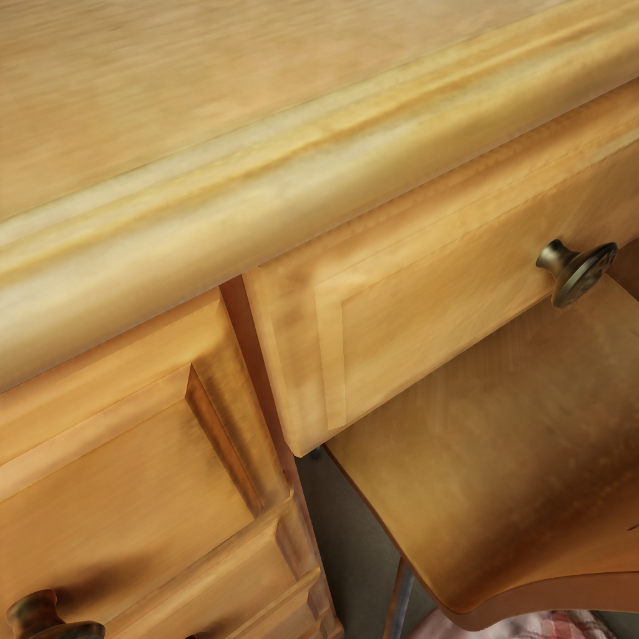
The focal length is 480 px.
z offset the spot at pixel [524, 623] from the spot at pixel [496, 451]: 7.7 inches
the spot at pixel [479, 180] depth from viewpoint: 5.8 inches
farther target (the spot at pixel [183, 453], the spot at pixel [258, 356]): the spot at pixel [258, 356]
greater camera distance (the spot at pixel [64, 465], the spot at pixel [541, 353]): the spot at pixel [541, 353]
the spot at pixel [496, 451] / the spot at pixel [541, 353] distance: 5.0 inches
